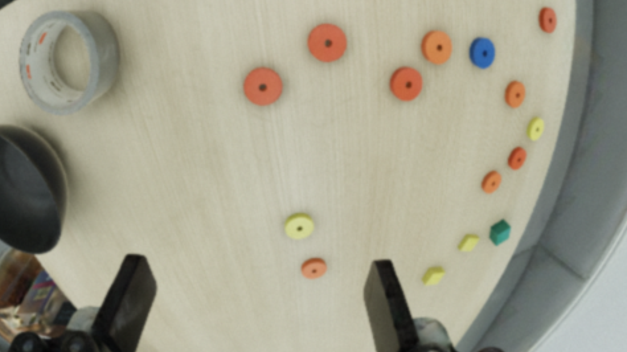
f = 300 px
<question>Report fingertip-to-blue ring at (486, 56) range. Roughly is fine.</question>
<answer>about 0.33 m</answer>
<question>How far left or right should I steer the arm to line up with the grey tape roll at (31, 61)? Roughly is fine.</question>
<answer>0.22 m left</answer>
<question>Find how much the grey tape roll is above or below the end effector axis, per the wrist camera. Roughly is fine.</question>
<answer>0.08 m up</answer>
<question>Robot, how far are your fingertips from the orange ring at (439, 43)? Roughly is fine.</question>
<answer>about 0.28 m</answer>
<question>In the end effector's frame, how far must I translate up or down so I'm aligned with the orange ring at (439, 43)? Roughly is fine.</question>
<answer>0.07 m up</answer>
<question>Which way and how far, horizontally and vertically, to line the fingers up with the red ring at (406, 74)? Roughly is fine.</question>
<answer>0.14 m right; 0.03 m up</answer>
